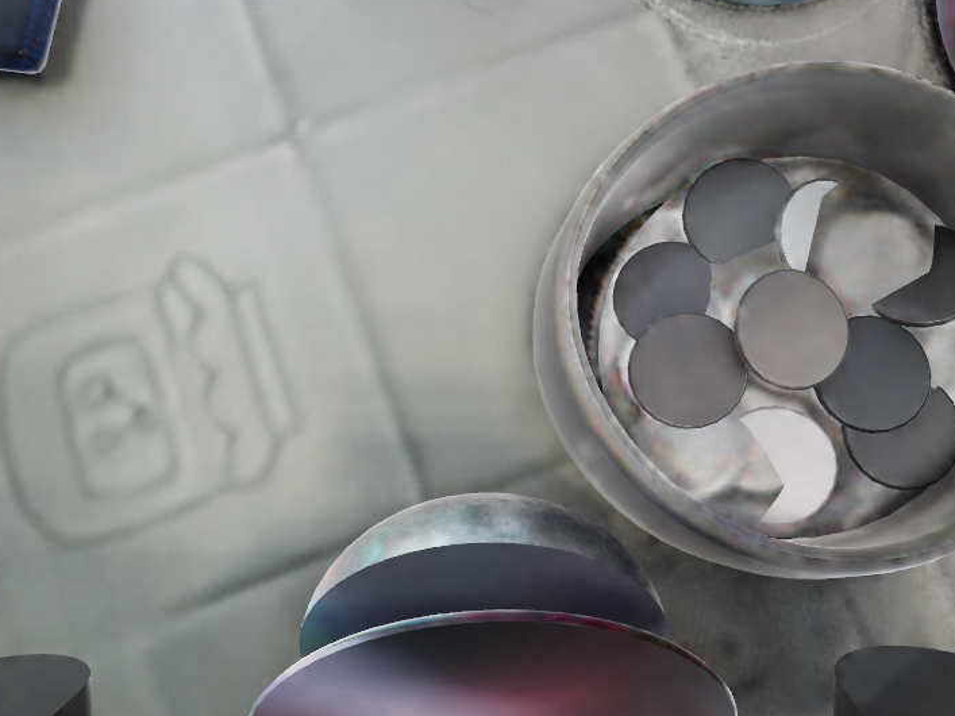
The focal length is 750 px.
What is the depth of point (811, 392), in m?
0.15
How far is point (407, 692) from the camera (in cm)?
11.2
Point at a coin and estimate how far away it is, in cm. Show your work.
Position in the image: (801, 459)
Edges: (781, 406), (804, 520)
Apparent size = √((804 − 781)² + (520 − 406)²) = 116 px
Real size ≈ 2.2 cm
Depth = focal length × real size ÷ apparent size = 750 × 2.2 ÷ 116 = 14.2 cm
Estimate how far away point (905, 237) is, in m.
0.15
